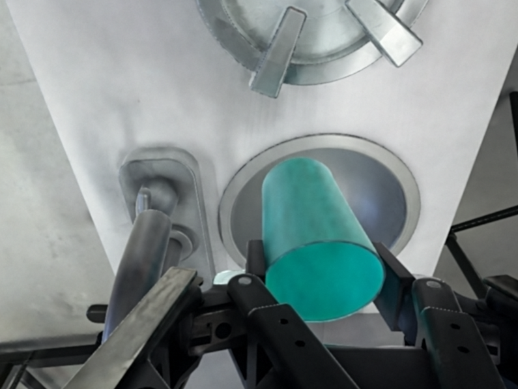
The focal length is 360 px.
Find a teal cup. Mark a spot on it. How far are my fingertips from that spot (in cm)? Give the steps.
Where the fingertips would meet: at (311, 257), depth ≈ 16.7 cm
Teal cup: at (329, 250), depth ≈ 18.0 cm
Forward = object depth − fingertip depth = 18.0 − 16.7 = 1.3 cm
Right of the fingertips ≈ 1.2 cm
Down from the fingertips ≈ -0.2 cm
Distance = √(forward² + right² + down²) = √(1.3² + 1.2² + (-0.2)²) = 1.8 cm
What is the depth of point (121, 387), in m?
0.07
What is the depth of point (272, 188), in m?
0.17
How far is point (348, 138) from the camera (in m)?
0.25
